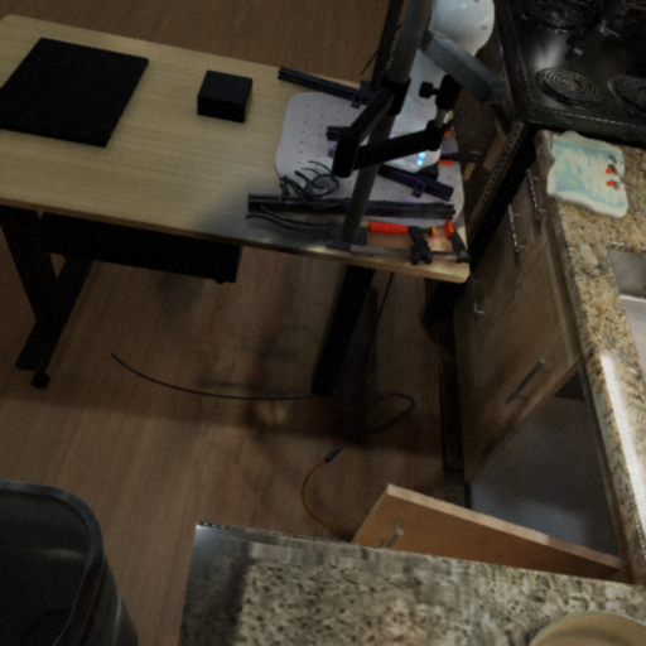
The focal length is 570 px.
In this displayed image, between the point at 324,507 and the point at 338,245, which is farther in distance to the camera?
the point at 324,507

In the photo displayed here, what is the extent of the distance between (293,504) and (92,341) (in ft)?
2.81

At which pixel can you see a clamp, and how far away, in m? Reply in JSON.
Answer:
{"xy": [416, 251], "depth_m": 1.184}

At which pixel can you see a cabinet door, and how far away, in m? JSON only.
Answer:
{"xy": [534, 334], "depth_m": 1.380}

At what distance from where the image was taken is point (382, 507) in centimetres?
99.2

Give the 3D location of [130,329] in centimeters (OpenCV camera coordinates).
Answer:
(-65.8, 2.4, 194.3)

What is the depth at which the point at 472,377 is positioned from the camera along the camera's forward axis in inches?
69.28

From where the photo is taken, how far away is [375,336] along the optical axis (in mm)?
2090

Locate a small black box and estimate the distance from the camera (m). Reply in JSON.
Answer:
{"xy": [213, 100], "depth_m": 1.338}

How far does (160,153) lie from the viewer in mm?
1266

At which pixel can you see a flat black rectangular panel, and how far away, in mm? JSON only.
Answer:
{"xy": [54, 106], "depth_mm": 1274}

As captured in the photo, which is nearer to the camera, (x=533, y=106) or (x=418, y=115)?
(x=418, y=115)

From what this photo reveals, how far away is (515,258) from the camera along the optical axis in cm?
157.5

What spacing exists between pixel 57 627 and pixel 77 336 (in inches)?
34.65

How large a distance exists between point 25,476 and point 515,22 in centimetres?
197.3

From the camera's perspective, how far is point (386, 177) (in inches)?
52.25

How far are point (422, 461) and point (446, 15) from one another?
4.190 feet

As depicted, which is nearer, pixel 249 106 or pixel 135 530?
pixel 249 106

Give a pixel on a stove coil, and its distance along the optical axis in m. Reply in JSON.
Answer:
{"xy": [635, 85], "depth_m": 1.586}

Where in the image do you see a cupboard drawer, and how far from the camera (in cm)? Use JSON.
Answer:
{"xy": [476, 297], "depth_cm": 184.7}

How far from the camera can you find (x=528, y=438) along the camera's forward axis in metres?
1.80

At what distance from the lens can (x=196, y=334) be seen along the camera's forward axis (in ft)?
6.47

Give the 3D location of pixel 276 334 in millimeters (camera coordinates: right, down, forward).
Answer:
(-164, 43, 2025)
